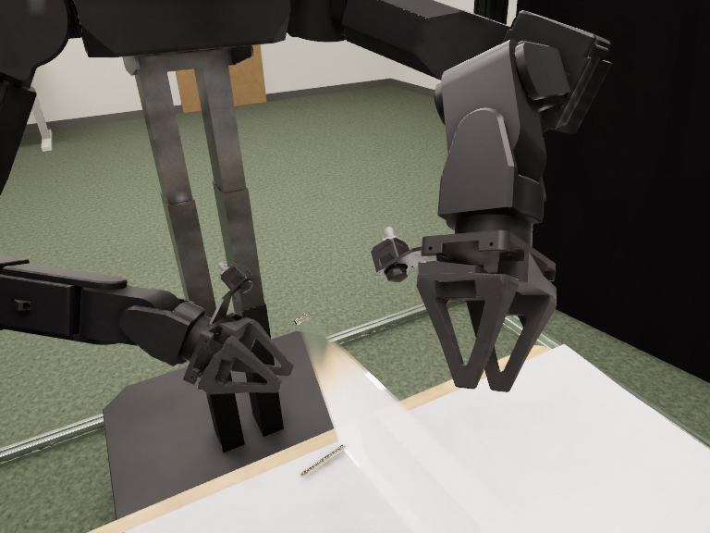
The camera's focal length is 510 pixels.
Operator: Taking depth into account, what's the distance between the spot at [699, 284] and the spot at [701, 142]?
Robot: 0.42 m.
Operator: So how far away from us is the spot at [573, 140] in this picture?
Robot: 1.68 m.
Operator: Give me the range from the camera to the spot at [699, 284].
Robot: 1.52 m.
